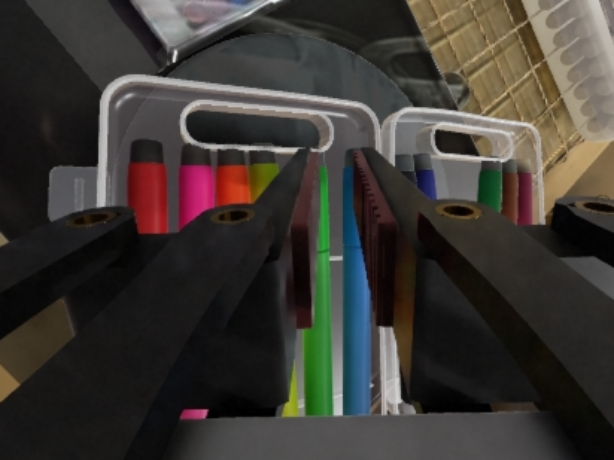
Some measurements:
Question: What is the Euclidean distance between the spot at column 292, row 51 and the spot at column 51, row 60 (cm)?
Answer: About 8.7 cm, straight-line.

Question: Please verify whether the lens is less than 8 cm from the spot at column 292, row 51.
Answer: No

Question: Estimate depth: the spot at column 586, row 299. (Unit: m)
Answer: Depth: 0.027 m.

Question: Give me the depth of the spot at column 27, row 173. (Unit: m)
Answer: Somewhere near 0.126 m.

